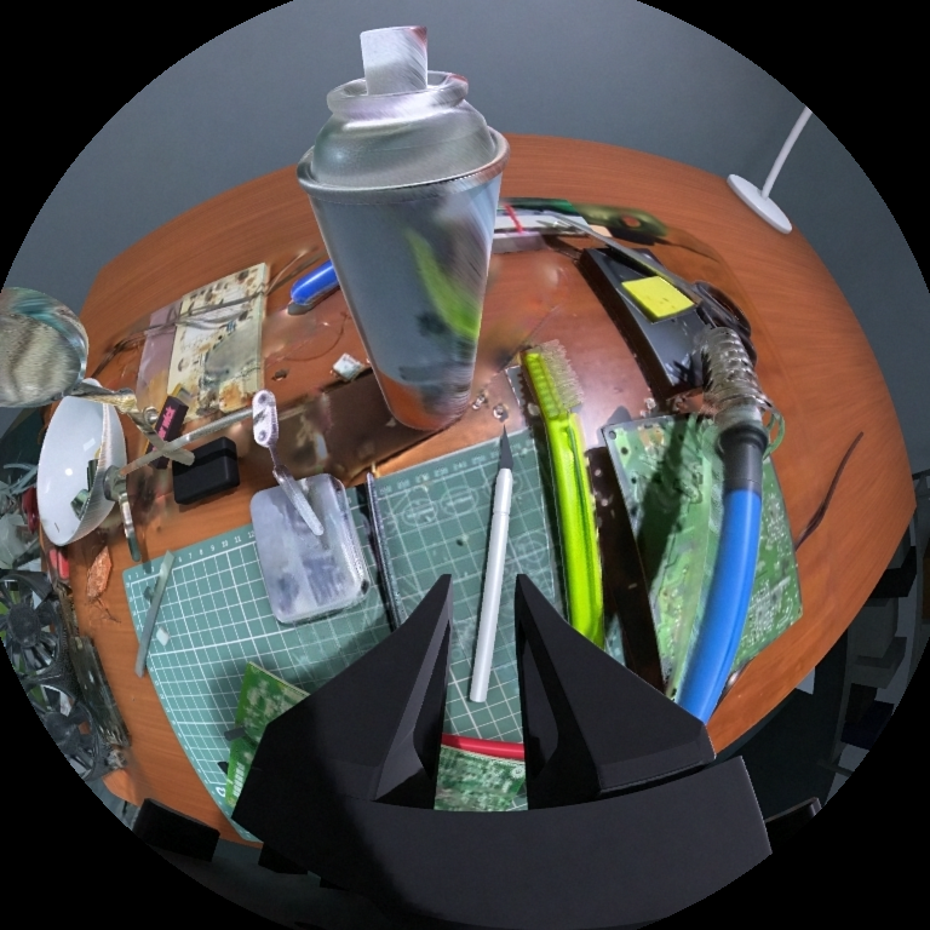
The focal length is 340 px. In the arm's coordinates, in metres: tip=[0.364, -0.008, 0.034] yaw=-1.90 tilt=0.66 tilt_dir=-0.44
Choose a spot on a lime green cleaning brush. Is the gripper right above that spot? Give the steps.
Lime green cleaning brush: pixel (577, 488)
Where the gripper would land: (473, 574)
Error right in the image ≈ 0.046 m
Error up in the image ≈ 0.039 m
Image right, in the arm's axes = (cos(yaw), sin(yaw)) = (cos(-1.90), sin(-1.90)) = (-0.323, -0.946)
Image up, in the arm's axes = (-sin(yaw), cos(yaw)) = (0.946, -0.323)
Move = error right × image right + error up × image up = 0.046 × (-0.323, -0.946) + 0.039 × (0.946, -0.323) = (0.022, -0.056) m
Goal = tip + move = (0.364, -0.008) + (0.022, -0.056) = (0.386, -0.064) m
Distance to move = √(0.022² + (-0.056)²) = 0.060 m
Lined up (within 0.02 m)? 0.060 ≥ 0.02, so no
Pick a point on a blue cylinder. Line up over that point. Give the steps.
Blue cylinder: pixel (315, 281)
Where the gripper would land: (473, 574)
Error right in the image ≈ -0.098 m
Error up in the image ≈ 0.164 m
Image right, in the arm's axes = (cos(yaw), sin(yaw)) = (cos(-1.90), sin(-1.90)) = (-0.323, -0.946)
Image up, in the arm's axes = (-sin(yaw), cos(yaw)) = (0.946, -0.323)
Move = error right × image right + error up × image up = -0.098 × (-0.323, -0.946) + 0.164 × (0.946, -0.323) = (0.187, 0.040) m
Goal = tip + move = (0.364, -0.008) + (0.187, 0.040) = (0.551, 0.032) m
Distance to move = √(0.187² + 0.040²) = 0.191 m
Lined up before moving (within 0.02 m)? 0.191 ≥ 0.02, so no
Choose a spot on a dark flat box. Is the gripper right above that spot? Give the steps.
Dark flat box: pixel (665, 345)
Where the gripper would land: (473, 574)
Error right in the image ≈ 0.121 m
Error up in the image ≈ 0.131 m
Image right, in the arm's axes = (cos(yaw), sin(yaw)) = (cos(-1.90), sin(-1.90)) = (-0.323, -0.946)
Image up, in the arm's axes = (-sin(yaw), cos(yaw)) = (0.946, -0.323)
Move = error right × image right + error up × image up = 0.121 × (-0.323, -0.946) + 0.131 × (0.946, -0.323) = (0.085, -0.157) m
Goal = tip + move = (0.364, -0.008) + (0.085, -0.157) = (0.449, -0.165) m
Distance to move = √(0.085² + (-0.157)²) = 0.179 m
Lined up (within 0.02 m)? 0.179 ≥ 0.02, so no
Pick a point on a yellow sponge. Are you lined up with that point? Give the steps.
Yellow sponge: pixel (665, 302)
Where the gripper would land: (473, 574)
Error right in the image ≈ 0.127 m
Error up in the image ≈ 0.163 m
Image right, in the arm's axes = (cos(yaw), sin(yaw)) = (cos(-1.90), sin(-1.90)) = (-0.323, -0.946)
Image up, in the arm's axes = (-sin(yaw), cos(yaw)) = (0.946, -0.323)
Move = error right × image right + error up × image up = 0.127 × (-0.323, -0.946) + 0.163 × (0.946, -0.323) = (0.113, -0.173) m
Goal = tip + move = (0.364, -0.008) + (0.113, -0.173) = (0.477, -0.181) m
Distance to move = √(0.113² + (-0.173)²) = 0.207 m
Lined up (within 0.02 m)? 0.207 ≥ 0.02, so no
